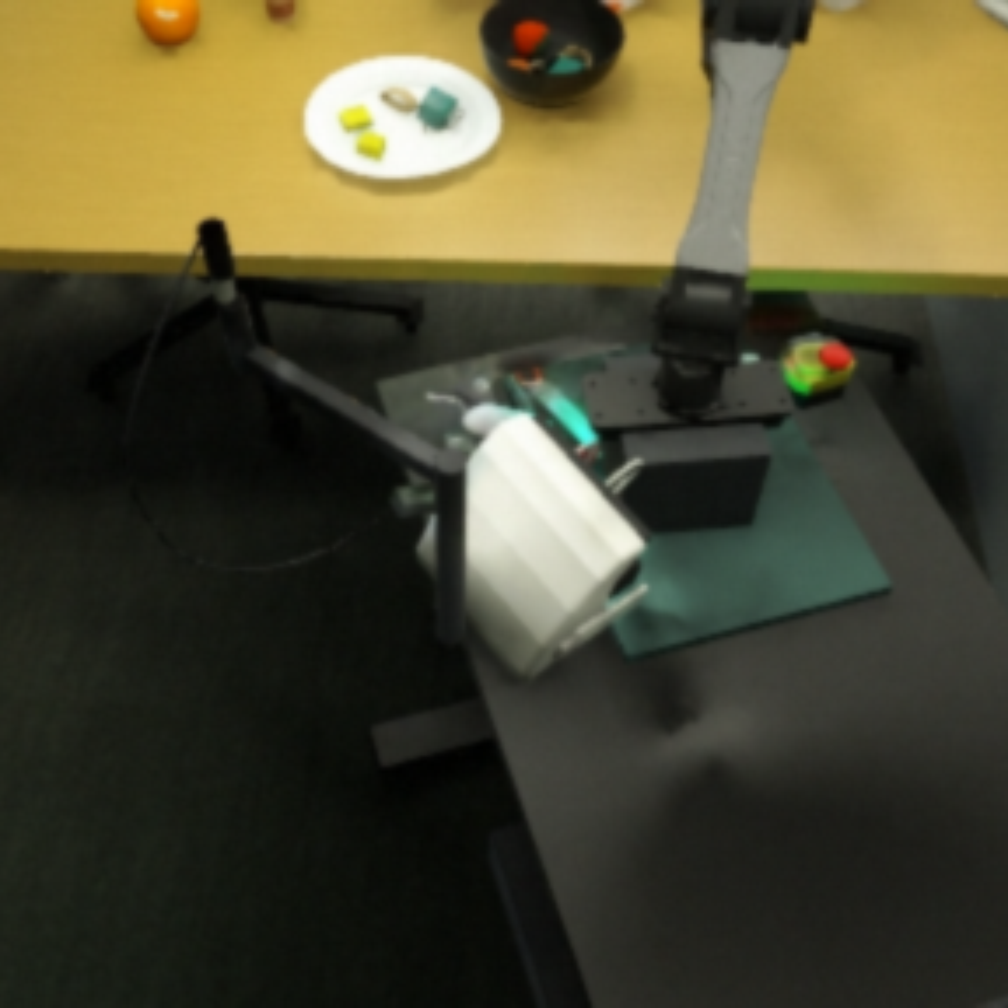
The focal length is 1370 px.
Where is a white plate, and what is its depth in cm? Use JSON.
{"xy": [407, 152], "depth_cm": 156.9}
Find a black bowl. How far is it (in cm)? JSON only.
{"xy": [554, 89], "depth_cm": 157.3}
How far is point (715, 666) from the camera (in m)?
1.324
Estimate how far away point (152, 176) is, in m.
1.543
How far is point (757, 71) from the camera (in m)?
1.157
